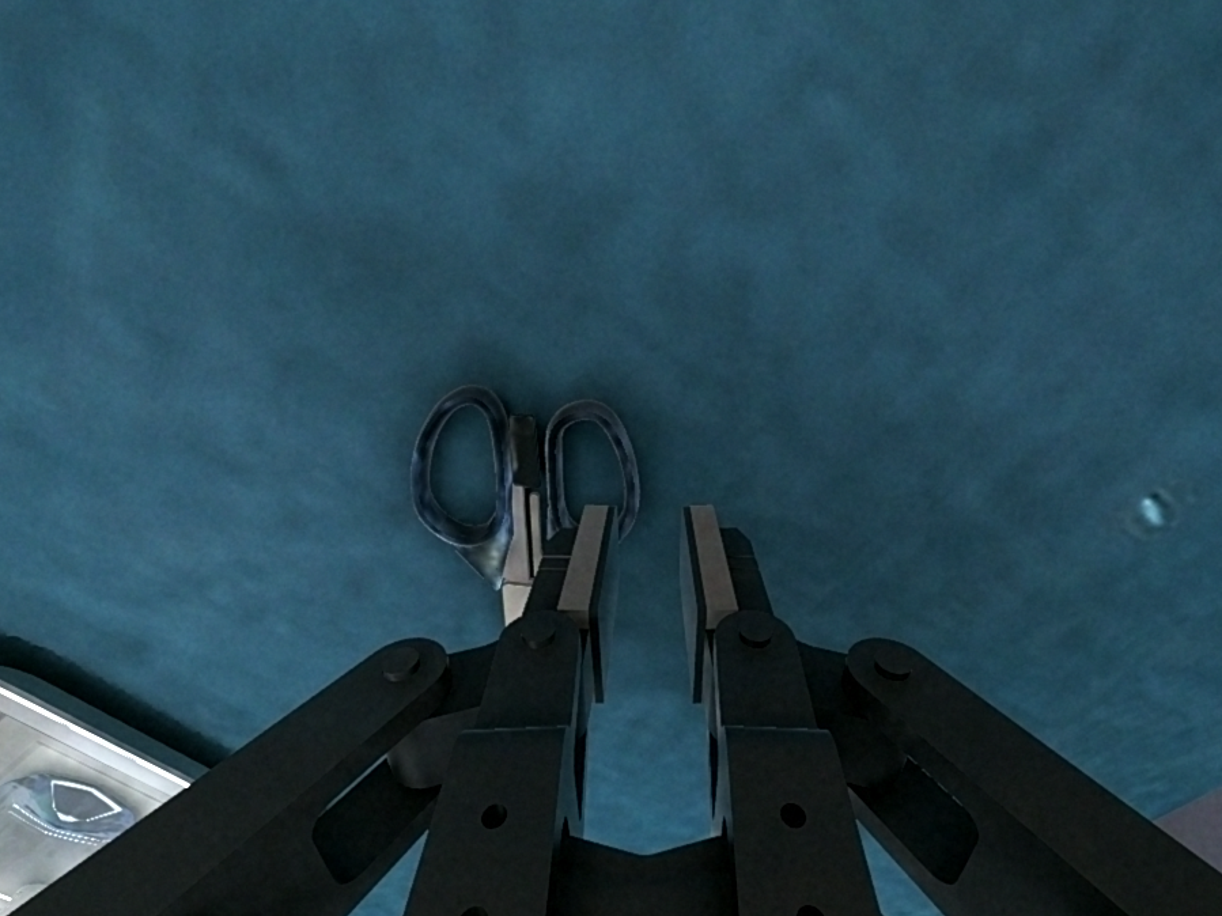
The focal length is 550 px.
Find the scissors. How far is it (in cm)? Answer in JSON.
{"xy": [494, 566], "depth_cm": 16.8}
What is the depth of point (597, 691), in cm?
9.8
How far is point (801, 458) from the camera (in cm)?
15.9
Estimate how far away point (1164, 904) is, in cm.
5.1
